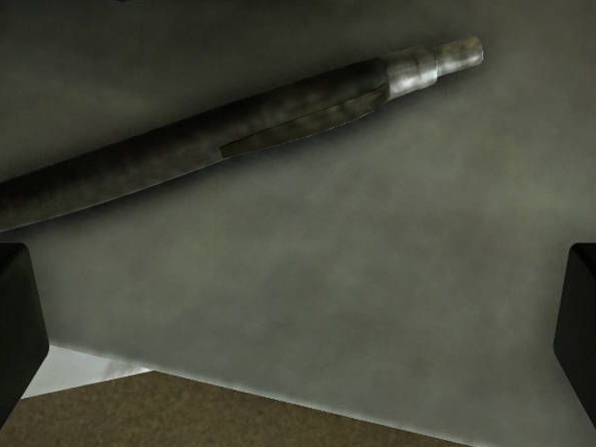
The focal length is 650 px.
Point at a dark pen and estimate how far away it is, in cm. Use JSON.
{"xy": [333, 90], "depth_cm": 13.5}
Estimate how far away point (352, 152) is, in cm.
14.5
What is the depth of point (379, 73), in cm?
13.6
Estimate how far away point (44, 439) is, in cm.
79.0
